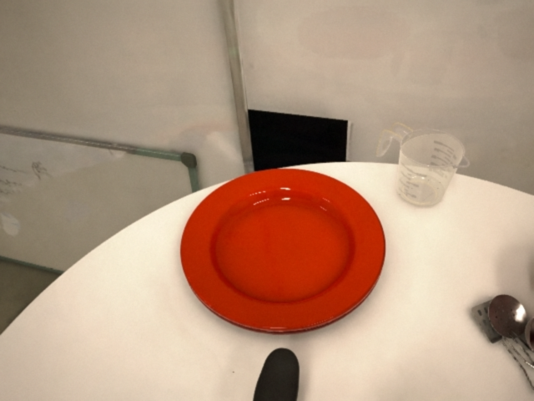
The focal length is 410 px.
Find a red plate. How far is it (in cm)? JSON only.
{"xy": [327, 247], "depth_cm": 52.6}
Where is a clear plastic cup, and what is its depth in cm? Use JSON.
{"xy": [430, 176], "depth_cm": 53.0}
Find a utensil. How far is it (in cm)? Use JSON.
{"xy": [497, 338], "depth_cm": 43.6}
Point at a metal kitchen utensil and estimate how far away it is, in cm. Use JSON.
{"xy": [516, 327], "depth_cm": 44.5}
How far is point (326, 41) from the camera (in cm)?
65.8
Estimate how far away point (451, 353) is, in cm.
43.2
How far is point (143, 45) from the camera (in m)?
0.776
